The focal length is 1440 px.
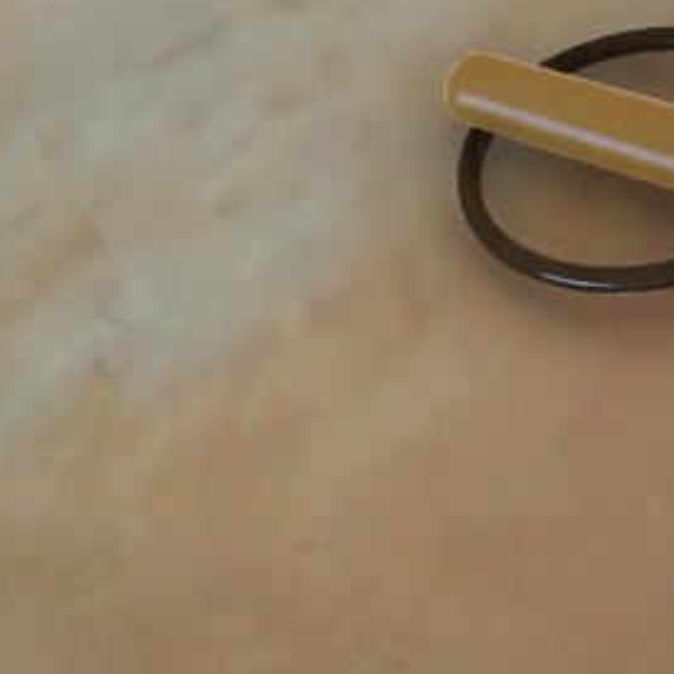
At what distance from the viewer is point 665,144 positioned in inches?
7.24

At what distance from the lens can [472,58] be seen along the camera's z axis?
198 millimetres

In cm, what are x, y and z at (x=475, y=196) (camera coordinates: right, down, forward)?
(1.9, -1.9, 19.5)

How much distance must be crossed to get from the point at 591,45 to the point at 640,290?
4.6 cm

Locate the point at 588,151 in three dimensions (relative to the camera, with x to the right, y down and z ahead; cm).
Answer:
(3.3, -2.4, 19.0)

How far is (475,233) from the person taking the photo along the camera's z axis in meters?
0.192

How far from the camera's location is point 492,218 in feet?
0.629

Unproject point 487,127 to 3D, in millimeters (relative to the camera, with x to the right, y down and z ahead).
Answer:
(21, -29, 199)

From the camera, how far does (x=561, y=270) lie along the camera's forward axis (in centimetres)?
18.2

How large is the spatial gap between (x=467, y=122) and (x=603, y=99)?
2.0 centimetres

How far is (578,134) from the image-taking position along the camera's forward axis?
0.623 feet

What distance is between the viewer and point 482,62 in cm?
19.7

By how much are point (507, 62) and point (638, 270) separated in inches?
1.47

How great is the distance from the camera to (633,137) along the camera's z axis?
0.610 ft

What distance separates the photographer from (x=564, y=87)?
0.628 ft

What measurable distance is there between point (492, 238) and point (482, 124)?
1.9 cm
